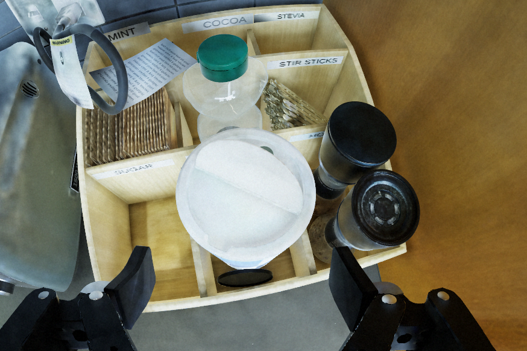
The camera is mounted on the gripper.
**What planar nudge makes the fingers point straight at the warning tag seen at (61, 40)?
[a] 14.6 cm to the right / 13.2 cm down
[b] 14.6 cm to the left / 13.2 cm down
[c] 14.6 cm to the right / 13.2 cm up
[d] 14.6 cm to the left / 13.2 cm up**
d

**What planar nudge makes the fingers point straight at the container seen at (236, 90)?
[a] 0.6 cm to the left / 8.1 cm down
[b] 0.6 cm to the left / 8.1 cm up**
b

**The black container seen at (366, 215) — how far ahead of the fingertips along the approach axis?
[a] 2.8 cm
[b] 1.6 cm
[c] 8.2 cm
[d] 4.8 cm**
d

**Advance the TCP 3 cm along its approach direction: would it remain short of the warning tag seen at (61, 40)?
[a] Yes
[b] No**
a

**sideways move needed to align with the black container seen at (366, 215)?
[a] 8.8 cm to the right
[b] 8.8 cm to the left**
a

